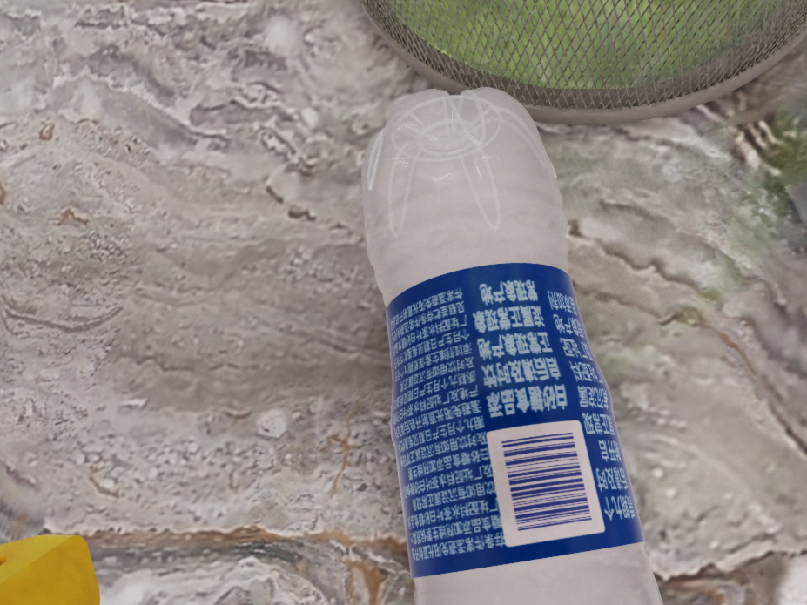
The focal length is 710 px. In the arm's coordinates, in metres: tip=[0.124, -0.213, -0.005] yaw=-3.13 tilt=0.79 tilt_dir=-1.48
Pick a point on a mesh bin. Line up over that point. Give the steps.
Mesh bin: at (657, 99)
Spot straight below the gripper: (474, 564)
Error right in the image ≈ 0.070 m
Error up in the image ≈ 0.167 m
Image right, in the arm's axes = (cos(yaw), sin(yaw)) = (cos(-3.13), sin(-3.13)) = (-1.000, -0.012)
Image up, in the arm's axes = (-sin(yaw), cos(yaw)) = (0.012, -1.000)
Move = error right × image right + error up × image up = 0.070 × (-1.000, -0.012) + 0.167 × (0.012, -1.000) = (-0.068, -0.168) m
Goal = tip + move = (0.124, -0.213) + (-0.068, -0.168) = (0.056, -0.381) m
Length of the move = √((-0.068)² + (-0.168)²) = 0.181 m
Lined up before moving (within 0.02 m)? 0.181 ≥ 0.02, so no
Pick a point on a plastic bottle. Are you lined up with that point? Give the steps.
Plastic bottle: at (452, 238)
Spot straight below the gripper: (474, 564)
Error right in the image ≈ -0.005 m
Error up in the image ≈ 0.084 m
Image right, in the arm's axes = (cos(yaw), sin(yaw)) = (cos(-3.13), sin(-3.13)) = (-1.000, -0.012)
Image up, in the arm's axes = (-sin(yaw), cos(yaw)) = (0.012, -1.000)
Move = error right × image right + error up × image up = -0.005 × (-1.000, -0.012) + 0.084 × (0.012, -1.000) = (0.006, -0.084) m
Goal = tip + move = (0.124, -0.213) + (0.006, -0.084) = (0.130, -0.297) m
Length of the move = √(0.006² + (-0.084)²) = 0.084 m
Lined up (within 0.02 m)? 0.084 ≥ 0.02, so no
